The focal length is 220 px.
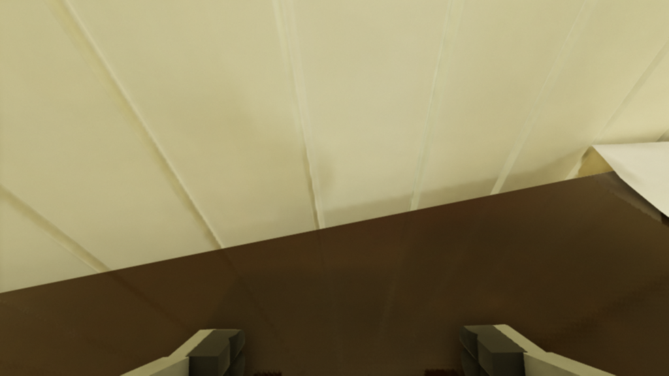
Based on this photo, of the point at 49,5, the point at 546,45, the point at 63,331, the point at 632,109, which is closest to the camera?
the point at 49,5

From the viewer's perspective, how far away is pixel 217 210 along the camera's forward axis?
0.157 metres

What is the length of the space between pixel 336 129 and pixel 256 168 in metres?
0.057

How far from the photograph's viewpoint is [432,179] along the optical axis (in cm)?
18.3

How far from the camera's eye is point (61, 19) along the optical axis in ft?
0.286

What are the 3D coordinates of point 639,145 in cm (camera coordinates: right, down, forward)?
(26.7, -3.7, 19.5)

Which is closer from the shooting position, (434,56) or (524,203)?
(434,56)

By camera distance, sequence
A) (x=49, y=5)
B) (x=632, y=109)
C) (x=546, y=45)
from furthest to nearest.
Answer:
(x=632, y=109)
(x=546, y=45)
(x=49, y=5)

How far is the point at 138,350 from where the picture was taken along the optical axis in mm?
104

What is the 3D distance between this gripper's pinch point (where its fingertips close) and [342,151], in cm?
10.6

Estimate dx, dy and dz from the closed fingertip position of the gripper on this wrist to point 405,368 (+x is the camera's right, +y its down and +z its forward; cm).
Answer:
(2.4, 1.9, 1.4)

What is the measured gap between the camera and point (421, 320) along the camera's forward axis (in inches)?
4.21

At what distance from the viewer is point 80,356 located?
4.11 inches

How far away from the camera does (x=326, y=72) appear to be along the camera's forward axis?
0.118 m

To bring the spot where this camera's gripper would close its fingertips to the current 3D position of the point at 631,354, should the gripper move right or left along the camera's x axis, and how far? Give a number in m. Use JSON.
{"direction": "right", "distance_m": 0.117}

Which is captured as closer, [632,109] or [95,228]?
[95,228]

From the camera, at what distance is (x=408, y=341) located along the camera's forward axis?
0.330 feet

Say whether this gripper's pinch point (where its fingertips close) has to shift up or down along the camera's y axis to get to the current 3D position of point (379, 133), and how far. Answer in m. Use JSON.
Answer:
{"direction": "up", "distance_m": 0.092}

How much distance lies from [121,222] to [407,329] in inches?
7.28

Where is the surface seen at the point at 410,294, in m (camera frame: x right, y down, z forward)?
(0.040, 0.055, 0.117)

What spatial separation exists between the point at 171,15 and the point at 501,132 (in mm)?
209

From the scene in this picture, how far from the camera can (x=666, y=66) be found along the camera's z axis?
0.530 ft

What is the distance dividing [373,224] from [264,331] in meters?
0.088

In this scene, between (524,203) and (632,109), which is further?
(632,109)

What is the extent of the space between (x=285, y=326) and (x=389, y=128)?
128 mm

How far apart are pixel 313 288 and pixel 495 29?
17.3cm

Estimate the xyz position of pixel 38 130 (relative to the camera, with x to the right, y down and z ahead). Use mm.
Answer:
(-142, -28, 107)
